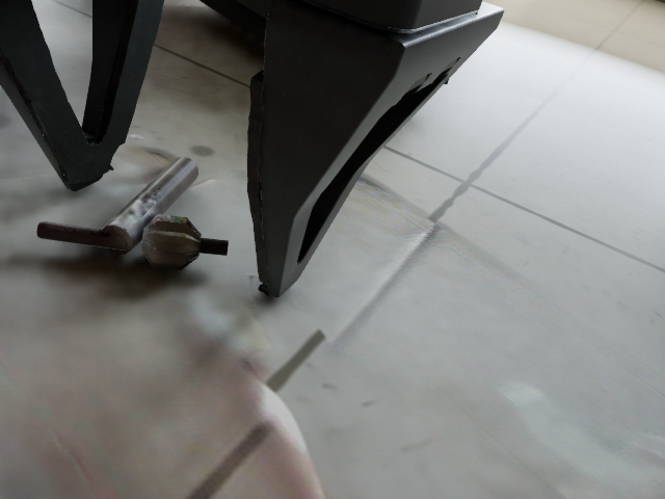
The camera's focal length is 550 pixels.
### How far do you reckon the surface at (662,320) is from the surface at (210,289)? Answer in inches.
5.6

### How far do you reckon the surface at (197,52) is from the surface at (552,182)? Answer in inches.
7.5

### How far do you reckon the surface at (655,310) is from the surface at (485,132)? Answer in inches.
5.5

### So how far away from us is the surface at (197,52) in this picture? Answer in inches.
11.4

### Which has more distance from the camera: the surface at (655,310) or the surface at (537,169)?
surface at (537,169)

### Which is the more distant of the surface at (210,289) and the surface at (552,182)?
surface at (552,182)

